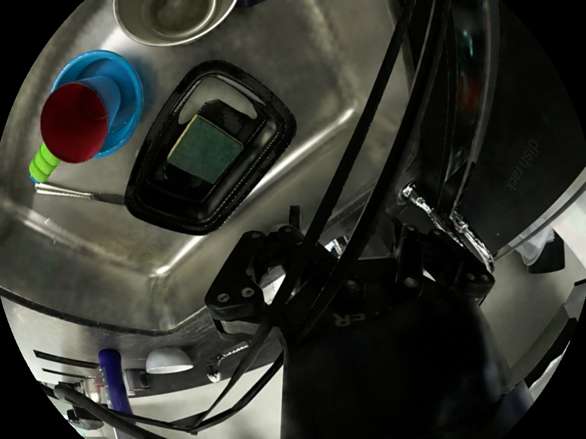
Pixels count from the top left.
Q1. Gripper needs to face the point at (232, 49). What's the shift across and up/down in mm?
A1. Shift it 108 mm left and 168 mm up.

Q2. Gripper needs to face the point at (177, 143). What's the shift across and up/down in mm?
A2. Shift it 182 mm left and 58 mm up.

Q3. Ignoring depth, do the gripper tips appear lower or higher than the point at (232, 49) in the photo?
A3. In the photo, the gripper tips appear lower than the point at (232, 49).

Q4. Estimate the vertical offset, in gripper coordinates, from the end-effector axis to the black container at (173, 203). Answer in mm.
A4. It's 31 mm down.

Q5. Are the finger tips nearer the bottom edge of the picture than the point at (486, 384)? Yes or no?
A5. No.

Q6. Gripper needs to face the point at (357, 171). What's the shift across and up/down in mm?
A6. Shift it 50 mm right and 10 mm up.

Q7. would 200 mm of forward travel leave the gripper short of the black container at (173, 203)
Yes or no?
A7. no

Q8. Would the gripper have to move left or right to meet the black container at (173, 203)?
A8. left

